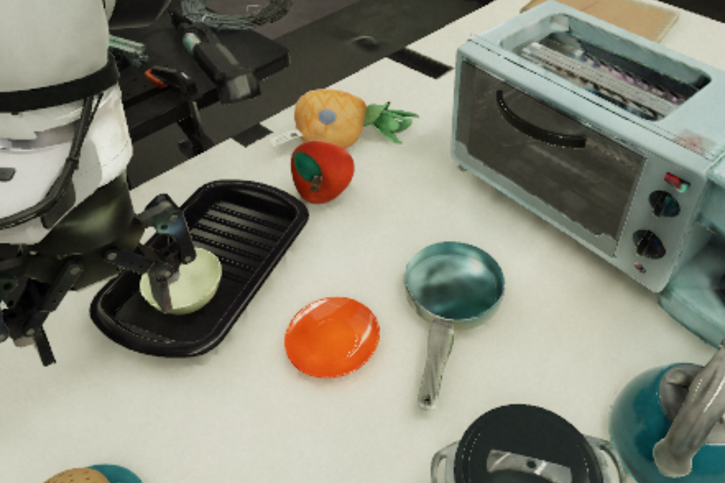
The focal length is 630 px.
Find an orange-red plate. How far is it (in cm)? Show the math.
Location: (309, 342)
Endpoints: (284, 337), (379, 337)
Size in pixels = 379 - 284 = 95 px
True size ≈ 9.8 cm
Distance from the camera = focal length × true size / size in pixels = 630 × 9.8 / 95 = 65.0 cm
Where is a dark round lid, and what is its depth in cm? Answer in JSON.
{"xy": [505, 457], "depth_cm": 47.4}
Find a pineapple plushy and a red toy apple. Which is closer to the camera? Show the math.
Pineapple plushy: pixel (347, 114), depth ≈ 86.6 cm
Red toy apple: pixel (323, 173), depth ≈ 77.4 cm
Comparison: 77.4 < 86.6
Closer to the camera: red toy apple
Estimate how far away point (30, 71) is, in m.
0.339
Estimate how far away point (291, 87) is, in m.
2.397
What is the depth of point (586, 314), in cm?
69.3
